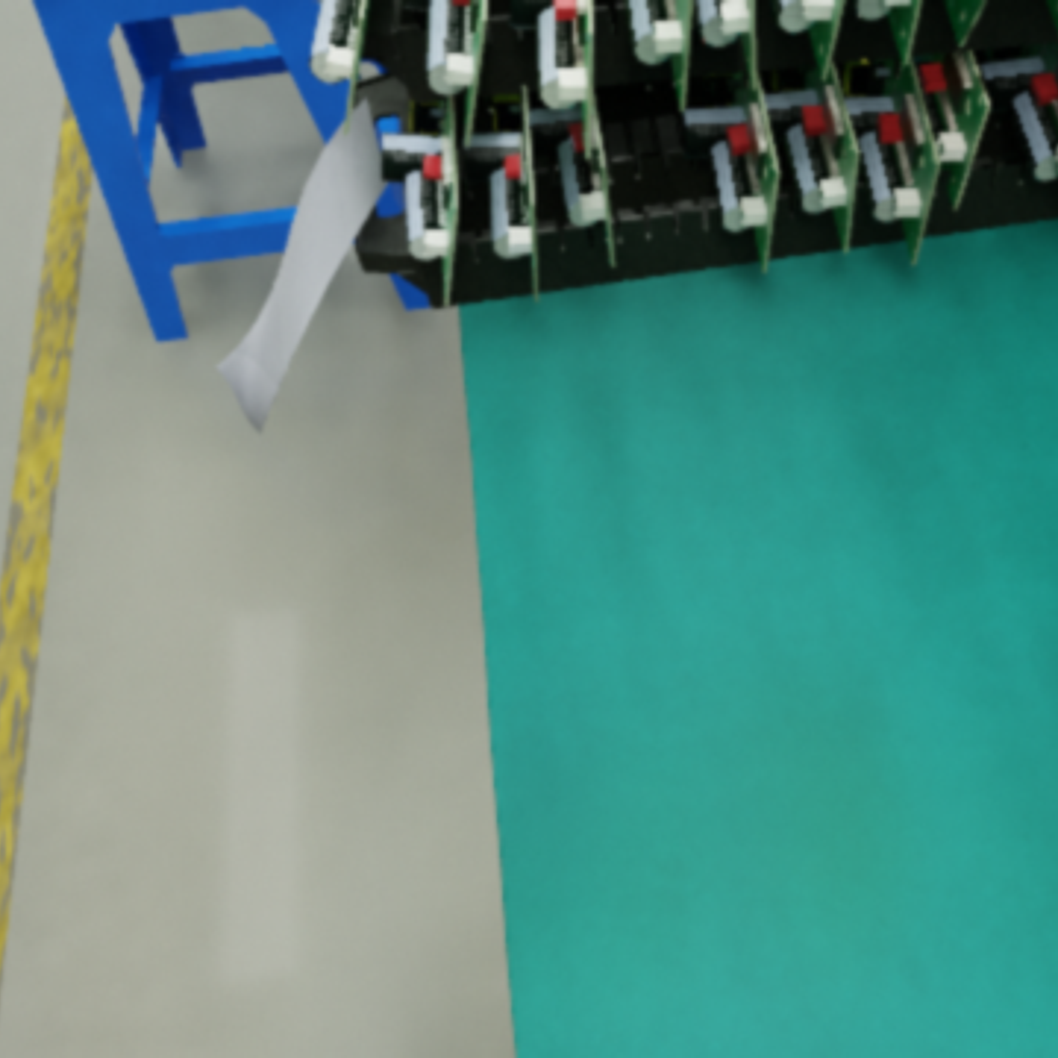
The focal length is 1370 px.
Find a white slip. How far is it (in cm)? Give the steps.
Pixel: (318, 239)
Opposite edges: (238, 401), (373, 129)
Size in the image = sqrt((373 - 238)^2 + (401 - 129)^2) = 304 px
True size ≈ 13.7 cm
Depth = focal length * true size / size in the image = 1370 * 13.7 / 304 = 61.7 cm
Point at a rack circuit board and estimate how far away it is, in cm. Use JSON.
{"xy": [650, 39], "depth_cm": 52.2}
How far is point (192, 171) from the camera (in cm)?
173.1
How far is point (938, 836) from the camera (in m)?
0.480
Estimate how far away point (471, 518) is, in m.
1.414
